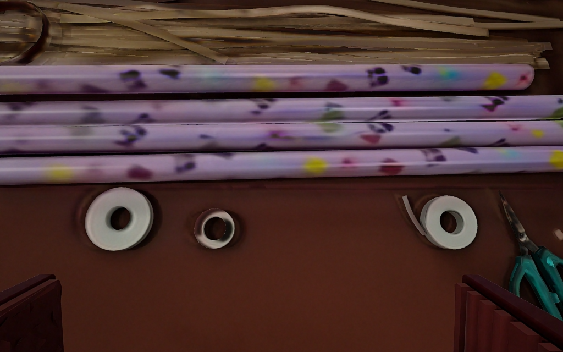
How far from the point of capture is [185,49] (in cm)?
36.1

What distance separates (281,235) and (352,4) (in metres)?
0.314

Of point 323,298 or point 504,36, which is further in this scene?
point 504,36

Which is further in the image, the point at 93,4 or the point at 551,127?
the point at 93,4

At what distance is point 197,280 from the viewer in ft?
0.996

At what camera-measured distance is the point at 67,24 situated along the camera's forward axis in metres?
0.365

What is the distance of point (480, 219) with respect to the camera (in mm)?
324

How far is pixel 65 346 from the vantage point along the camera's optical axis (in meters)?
0.287

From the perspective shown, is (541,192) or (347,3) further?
(347,3)

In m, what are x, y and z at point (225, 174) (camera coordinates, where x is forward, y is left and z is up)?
(0.309, 0.058, 0.001)

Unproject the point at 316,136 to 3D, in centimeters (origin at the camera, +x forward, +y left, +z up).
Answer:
(31.3, -3.7, 4.2)

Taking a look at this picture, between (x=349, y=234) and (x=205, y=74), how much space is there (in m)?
0.231

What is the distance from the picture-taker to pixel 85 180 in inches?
12.10

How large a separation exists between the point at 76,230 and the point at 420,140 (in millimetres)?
380

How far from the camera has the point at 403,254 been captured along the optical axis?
31.3 centimetres

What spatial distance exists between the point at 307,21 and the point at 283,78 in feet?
0.345

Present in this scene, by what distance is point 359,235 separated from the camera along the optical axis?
0.317 metres
